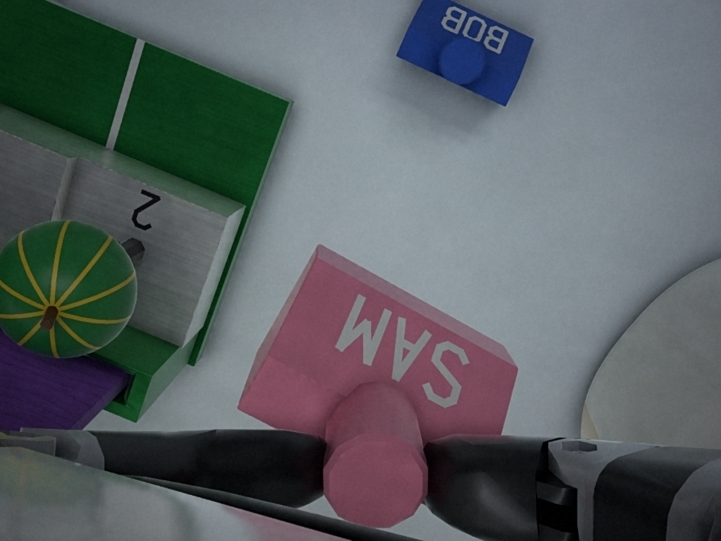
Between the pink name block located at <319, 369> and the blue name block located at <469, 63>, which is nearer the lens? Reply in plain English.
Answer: Depth-wise, of the blue name block located at <469, 63> and the pink name block located at <319, 369>, the nearer is the pink name block.
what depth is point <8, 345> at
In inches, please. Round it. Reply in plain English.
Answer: Point <8, 345> sits 9 inches from the camera.
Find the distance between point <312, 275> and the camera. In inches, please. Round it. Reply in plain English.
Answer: The estimated depth of point <312, 275> from the camera is 5 inches.
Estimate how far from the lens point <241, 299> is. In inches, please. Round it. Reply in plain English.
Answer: Relative to the camera, point <241, 299> sits at a depth of 12 inches.
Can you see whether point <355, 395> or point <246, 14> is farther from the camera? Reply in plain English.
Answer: Of the two, point <355, 395> and point <246, 14>, the farther is point <246, 14>.
